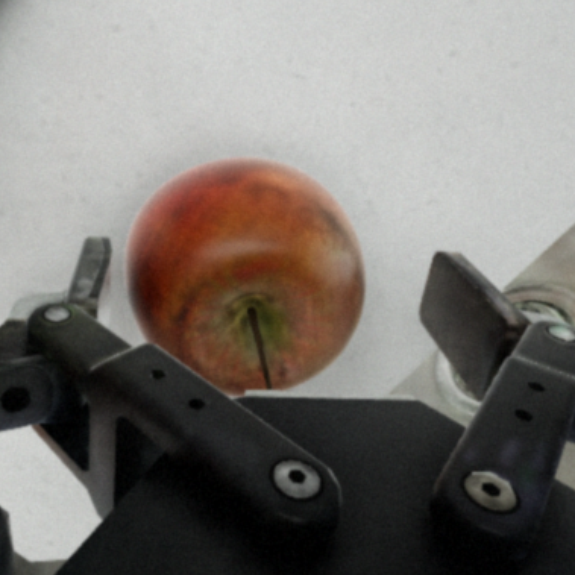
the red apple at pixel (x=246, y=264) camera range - 14.2 centimetres.
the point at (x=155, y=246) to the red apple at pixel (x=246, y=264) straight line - 2.4 centimetres.
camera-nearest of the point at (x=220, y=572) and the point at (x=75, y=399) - The point at (x=220, y=572).
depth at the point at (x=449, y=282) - 16.3 centimetres.
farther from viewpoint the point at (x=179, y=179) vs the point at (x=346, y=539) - The point at (x=179, y=179).
